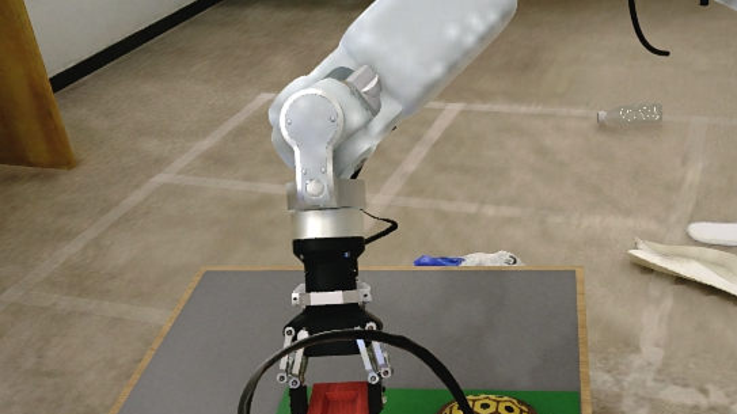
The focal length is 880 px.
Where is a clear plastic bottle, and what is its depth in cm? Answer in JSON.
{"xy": [620, 113], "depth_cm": 235.7}
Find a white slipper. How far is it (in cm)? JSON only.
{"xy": [714, 235], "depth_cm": 186.3}
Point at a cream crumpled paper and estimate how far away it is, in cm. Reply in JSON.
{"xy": [714, 273], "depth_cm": 171.3}
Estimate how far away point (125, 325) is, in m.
1.747
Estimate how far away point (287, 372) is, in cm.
83.8
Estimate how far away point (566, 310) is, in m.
1.263
